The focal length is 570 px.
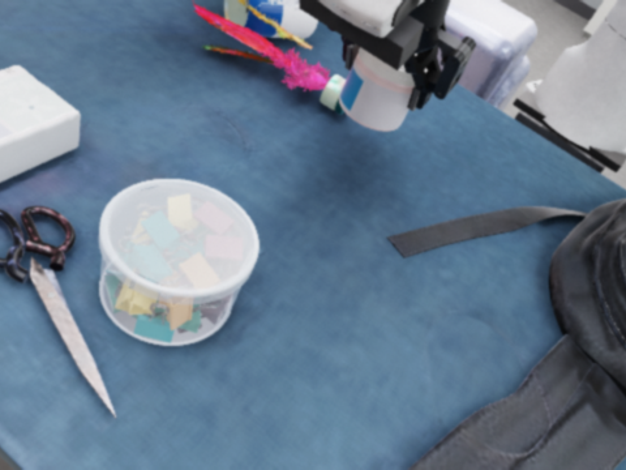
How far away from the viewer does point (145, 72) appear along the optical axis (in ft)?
1.922

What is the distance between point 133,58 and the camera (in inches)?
23.48

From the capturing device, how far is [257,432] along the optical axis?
359 mm

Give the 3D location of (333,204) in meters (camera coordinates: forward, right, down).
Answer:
(0.539, 0.019, -0.029)

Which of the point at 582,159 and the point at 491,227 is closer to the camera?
the point at 491,227

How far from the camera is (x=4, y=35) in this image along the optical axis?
551 millimetres

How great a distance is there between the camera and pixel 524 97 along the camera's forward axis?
83.8 cm

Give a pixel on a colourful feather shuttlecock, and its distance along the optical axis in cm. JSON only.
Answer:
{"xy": [337, 86], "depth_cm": 62.7}

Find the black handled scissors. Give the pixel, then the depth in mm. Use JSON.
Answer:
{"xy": [56, 303], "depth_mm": 368}

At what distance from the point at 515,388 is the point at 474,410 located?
0.051 m

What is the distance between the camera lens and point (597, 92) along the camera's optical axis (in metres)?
0.763

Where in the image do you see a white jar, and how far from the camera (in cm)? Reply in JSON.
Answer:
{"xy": [376, 110], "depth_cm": 55.1}

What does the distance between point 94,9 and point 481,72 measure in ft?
2.005

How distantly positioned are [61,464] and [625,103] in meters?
0.773

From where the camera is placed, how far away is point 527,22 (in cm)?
101.9

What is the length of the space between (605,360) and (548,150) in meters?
0.360

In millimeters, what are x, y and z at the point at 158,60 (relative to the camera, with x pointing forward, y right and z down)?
(608, -165, -186)

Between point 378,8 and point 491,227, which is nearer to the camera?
point 378,8

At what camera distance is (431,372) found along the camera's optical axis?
43.8 centimetres
